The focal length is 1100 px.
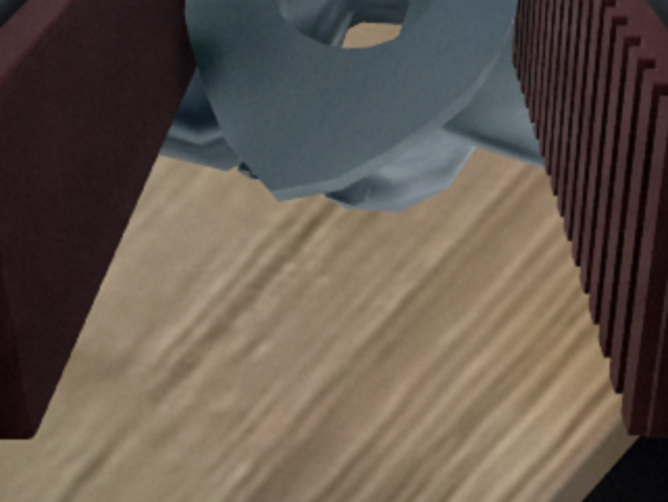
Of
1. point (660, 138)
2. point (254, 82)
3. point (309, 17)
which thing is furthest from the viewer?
point (309, 17)

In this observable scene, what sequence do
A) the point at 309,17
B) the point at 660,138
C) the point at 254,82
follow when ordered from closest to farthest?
the point at 660,138 < the point at 254,82 < the point at 309,17

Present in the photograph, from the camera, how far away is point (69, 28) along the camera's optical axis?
0.074 metres

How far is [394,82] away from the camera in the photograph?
0.373 feet

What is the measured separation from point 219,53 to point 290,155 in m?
0.013

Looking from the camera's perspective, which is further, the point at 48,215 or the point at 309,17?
the point at 309,17

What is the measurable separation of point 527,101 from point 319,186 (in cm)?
2.3

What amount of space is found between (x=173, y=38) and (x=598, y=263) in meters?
0.054

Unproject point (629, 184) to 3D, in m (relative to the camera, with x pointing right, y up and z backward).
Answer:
(0.018, 0.004, -0.067)

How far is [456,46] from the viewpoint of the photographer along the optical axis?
114mm

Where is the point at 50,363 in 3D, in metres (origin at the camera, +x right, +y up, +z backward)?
(-0.018, -0.007, -0.071)

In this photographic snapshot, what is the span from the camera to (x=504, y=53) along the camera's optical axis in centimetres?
13.1

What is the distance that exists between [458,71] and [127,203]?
4.0 centimetres

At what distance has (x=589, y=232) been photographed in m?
0.079

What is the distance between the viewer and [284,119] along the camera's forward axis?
0.114m

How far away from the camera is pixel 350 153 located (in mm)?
113

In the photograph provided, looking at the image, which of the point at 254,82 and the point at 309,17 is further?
the point at 309,17

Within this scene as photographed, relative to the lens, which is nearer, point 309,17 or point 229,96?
point 229,96

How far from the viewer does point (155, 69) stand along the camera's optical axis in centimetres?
10.1

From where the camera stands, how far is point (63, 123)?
0.073 m

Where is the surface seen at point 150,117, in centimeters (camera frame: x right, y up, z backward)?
(-1.6, 1.2, -10.0)

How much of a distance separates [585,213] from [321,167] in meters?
0.039

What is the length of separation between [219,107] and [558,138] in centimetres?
3.9
